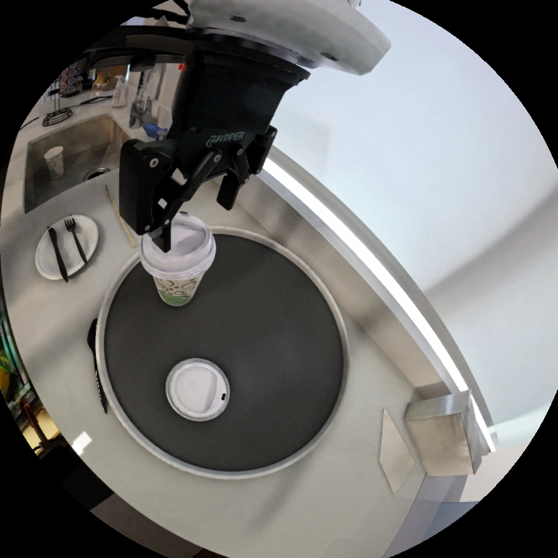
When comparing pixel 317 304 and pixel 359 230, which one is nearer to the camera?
pixel 317 304

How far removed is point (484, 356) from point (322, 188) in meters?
0.681

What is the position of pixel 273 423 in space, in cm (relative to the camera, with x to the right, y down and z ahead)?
(-0.8, 22.3, 26.4)

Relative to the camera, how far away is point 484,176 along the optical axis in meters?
0.217

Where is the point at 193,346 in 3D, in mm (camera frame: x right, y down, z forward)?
(-125, 100, 274)

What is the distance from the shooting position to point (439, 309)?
416 millimetres

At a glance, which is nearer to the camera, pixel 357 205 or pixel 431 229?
pixel 431 229

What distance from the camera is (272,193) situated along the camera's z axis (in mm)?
432

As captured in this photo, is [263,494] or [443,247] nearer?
[263,494]

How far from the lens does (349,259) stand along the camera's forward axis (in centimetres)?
42.3

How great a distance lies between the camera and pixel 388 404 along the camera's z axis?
0.400m

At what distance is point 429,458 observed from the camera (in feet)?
1.041

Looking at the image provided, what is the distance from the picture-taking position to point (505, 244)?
24.1 cm

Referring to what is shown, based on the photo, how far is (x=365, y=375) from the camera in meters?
0.414

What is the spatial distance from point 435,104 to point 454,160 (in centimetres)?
11.4

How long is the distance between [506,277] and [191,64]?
608 mm

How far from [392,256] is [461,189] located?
22.6 cm
